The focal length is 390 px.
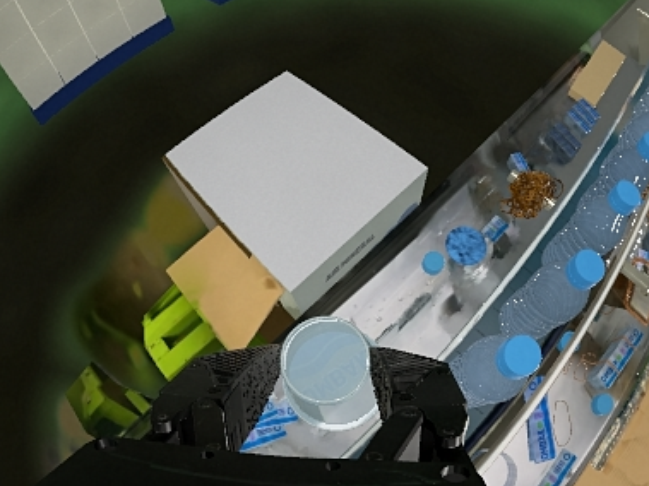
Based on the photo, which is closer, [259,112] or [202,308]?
[202,308]

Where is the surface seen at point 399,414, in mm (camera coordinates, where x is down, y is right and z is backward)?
(52, 22, -109)

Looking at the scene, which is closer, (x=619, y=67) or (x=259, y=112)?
(x=259, y=112)

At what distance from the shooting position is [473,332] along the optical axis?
454mm

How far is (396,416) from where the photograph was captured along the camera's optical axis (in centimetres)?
10.8

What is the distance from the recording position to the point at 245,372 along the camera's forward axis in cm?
14.7

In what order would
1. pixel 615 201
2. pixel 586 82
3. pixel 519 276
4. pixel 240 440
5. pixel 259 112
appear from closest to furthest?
pixel 240 440, pixel 615 201, pixel 519 276, pixel 259 112, pixel 586 82

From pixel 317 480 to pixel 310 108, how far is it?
0.593m

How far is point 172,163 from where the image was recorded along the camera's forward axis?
57.9cm

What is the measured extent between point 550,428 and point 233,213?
0.527 m

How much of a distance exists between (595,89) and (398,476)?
0.969 m

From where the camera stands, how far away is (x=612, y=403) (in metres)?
0.435

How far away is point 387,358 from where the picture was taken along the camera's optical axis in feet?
0.525

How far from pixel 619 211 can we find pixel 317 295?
39.4 cm

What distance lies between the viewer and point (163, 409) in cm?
10.9

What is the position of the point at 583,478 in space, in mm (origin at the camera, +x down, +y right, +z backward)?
(420, 438, -497)

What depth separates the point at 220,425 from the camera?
0.103 m
